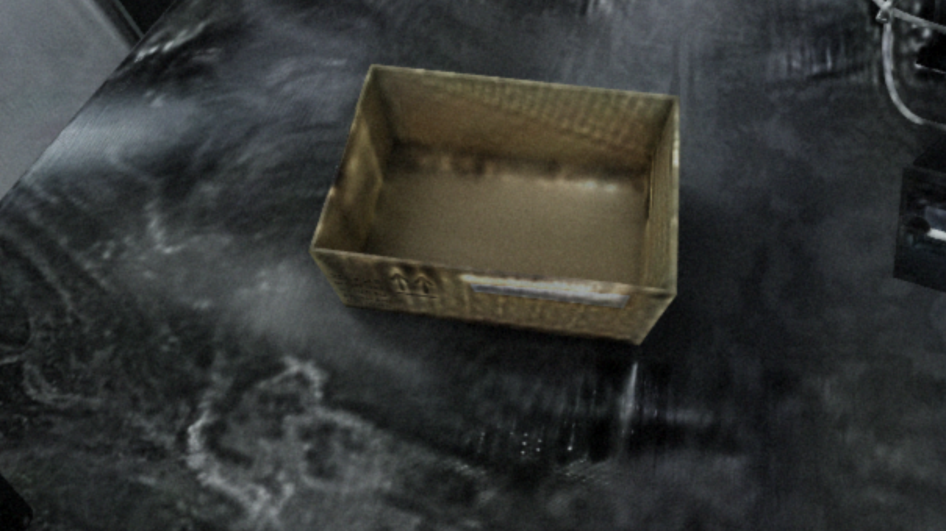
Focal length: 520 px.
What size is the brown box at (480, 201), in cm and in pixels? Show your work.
Real span: about 23.4 cm
Endpoints: (330, 186), (678, 222)
Apparent span = sqrt((678 - 330)^2 + (222 - 186)^2) = 350 px
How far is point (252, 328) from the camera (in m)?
0.39
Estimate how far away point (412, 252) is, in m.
0.41
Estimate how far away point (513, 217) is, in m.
0.43
